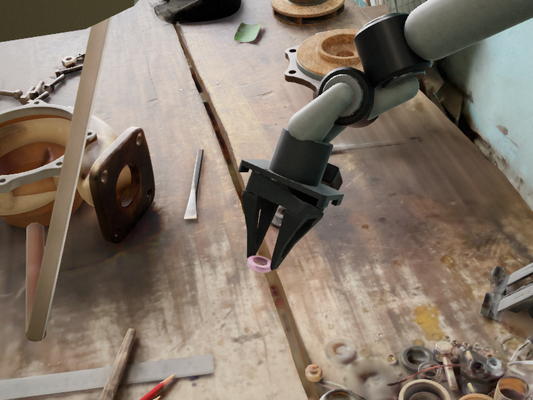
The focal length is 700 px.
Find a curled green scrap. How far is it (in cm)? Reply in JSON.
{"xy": [248, 31], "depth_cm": 131.7}
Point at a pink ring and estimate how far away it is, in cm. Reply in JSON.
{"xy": [257, 267], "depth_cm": 74.1}
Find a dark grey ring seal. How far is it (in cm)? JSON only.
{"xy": [429, 355], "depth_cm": 71.4}
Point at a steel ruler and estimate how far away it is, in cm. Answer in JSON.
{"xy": [75, 384], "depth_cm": 71.9}
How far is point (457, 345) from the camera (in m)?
0.728
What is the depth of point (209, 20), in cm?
136.9
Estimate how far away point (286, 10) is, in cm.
130.9
